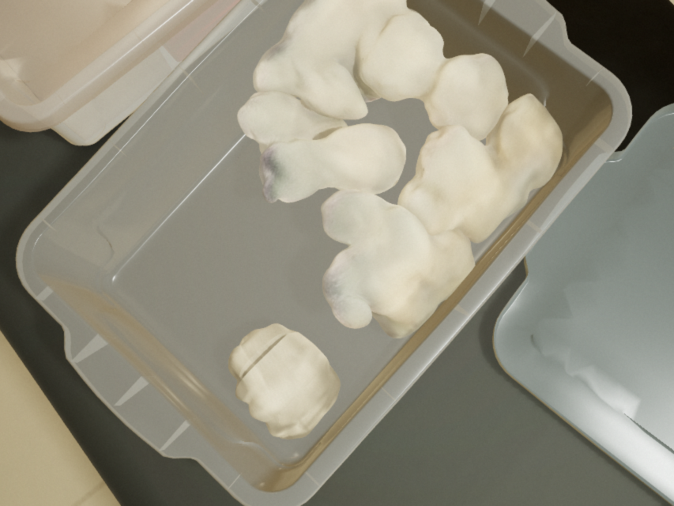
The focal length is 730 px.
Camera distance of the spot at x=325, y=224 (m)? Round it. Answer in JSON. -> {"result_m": 0.56}
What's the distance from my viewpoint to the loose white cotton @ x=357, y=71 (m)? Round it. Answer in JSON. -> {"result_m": 0.59}
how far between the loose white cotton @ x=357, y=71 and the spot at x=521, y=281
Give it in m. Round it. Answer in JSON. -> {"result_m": 0.22}
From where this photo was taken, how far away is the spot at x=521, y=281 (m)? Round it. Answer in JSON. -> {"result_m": 0.60}
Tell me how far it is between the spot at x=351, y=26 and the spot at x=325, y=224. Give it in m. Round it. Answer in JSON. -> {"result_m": 0.16}
